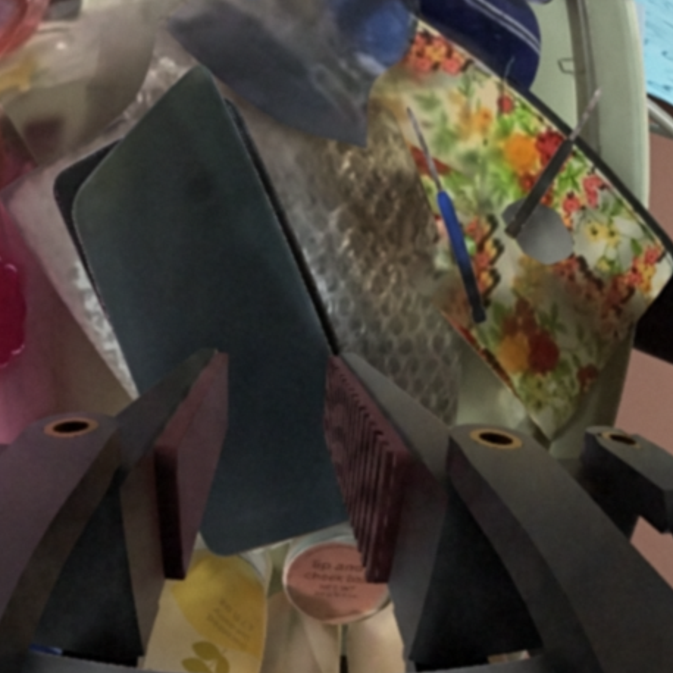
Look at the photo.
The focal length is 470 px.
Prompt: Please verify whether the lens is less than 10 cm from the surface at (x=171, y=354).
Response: no

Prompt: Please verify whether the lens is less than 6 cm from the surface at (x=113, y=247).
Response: no

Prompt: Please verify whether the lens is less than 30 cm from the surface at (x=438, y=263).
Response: yes

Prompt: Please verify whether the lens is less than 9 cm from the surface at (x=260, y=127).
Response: no

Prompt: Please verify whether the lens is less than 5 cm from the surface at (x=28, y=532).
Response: yes

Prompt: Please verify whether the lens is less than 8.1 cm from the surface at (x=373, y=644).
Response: no

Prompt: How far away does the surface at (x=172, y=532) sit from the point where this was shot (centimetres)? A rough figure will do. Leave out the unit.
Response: 5

